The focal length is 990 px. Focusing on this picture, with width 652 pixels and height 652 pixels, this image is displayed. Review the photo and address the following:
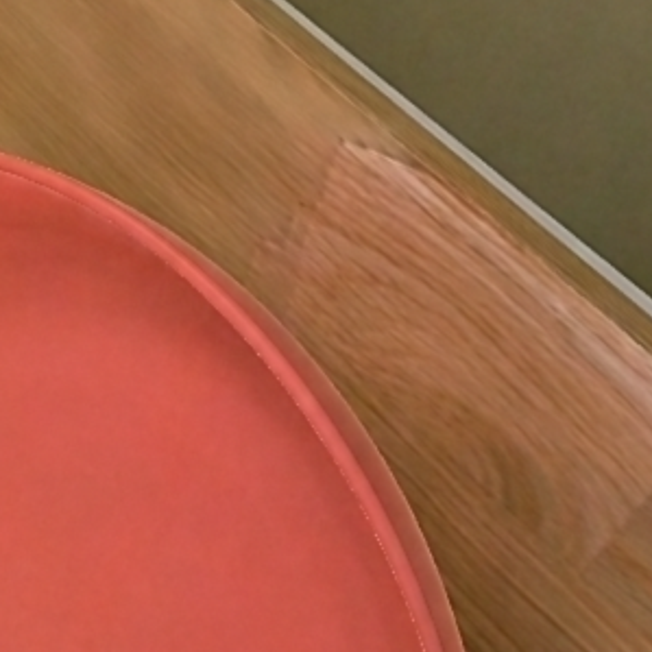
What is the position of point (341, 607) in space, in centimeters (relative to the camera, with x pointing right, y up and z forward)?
(0.3, -4.7, 16.6)

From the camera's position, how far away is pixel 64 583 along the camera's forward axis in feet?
0.676

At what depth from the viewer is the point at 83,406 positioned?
0.194 metres

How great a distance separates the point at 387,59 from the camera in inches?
16.83

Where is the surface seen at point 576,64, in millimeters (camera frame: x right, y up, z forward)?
(100, 104, 384)

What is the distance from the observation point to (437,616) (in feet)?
0.422

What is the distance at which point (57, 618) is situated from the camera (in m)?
0.209

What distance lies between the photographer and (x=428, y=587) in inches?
5.10

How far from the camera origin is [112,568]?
198 mm

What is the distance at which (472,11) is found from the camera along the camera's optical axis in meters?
0.405

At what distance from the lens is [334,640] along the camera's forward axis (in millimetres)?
168
